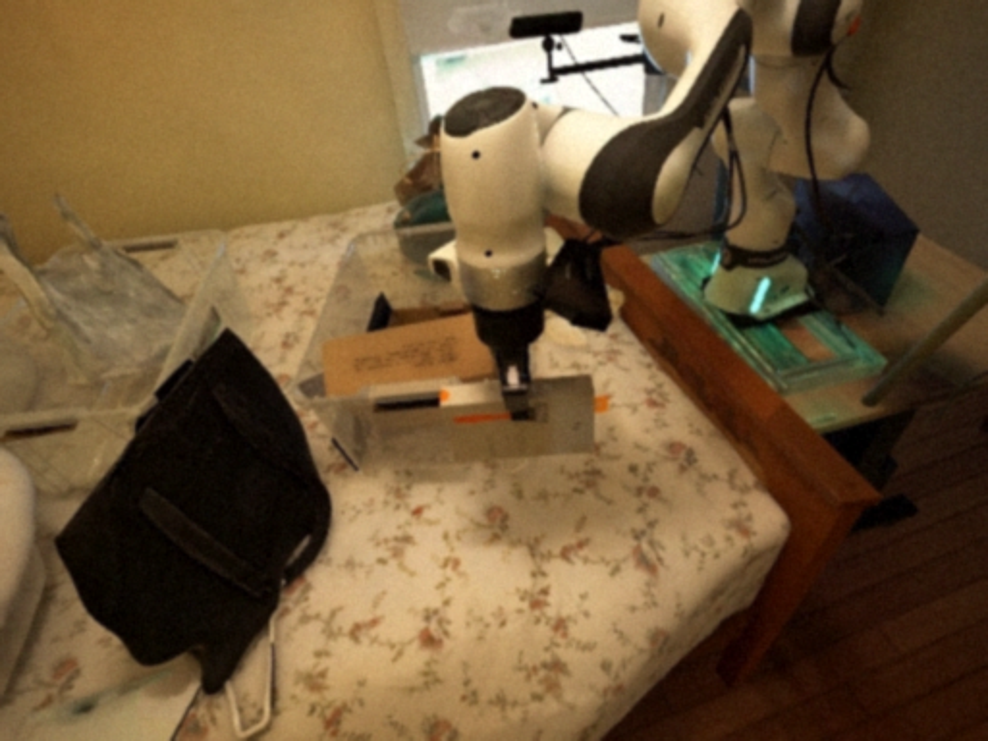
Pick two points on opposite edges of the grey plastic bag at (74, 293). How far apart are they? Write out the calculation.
Physical span: about 24.6 cm
Edge pixels: (33, 317), (134, 259)
Span in pixels = sqrt((134 - 33)^2 + (317 - 259)^2) = 116 px
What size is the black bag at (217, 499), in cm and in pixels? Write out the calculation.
Physical span: about 42.5 cm
Edge pixels: (118, 638), (288, 401)
Span in pixels = sqrt((288 - 118)^2 + (638 - 401)^2) = 292 px
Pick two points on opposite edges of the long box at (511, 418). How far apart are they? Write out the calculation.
Physical span: about 20.4 cm
Edge pixels: (445, 424), (601, 412)
Span in pixels = sqrt((601 - 445)^2 + (424 - 412)^2) = 156 px
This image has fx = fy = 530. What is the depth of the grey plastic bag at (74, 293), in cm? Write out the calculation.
Depth = focal length * physical span / span in pixels = 530 * 24.6 / 116 = 112.4 cm
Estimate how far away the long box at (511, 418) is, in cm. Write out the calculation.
Depth = focal length * physical span / span in pixels = 530 * 20.4 / 156 = 69.3 cm
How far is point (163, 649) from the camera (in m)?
0.68
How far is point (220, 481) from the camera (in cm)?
79.0
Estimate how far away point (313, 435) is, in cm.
109.4
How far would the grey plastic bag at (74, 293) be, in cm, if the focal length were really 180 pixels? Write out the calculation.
Depth = focal length * physical span / span in pixels = 180 * 24.6 / 116 = 38.2 cm
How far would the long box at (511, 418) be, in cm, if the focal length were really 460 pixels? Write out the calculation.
Depth = focal length * physical span / span in pixels = 460 * 20.4 / 156 = 60.2 cm
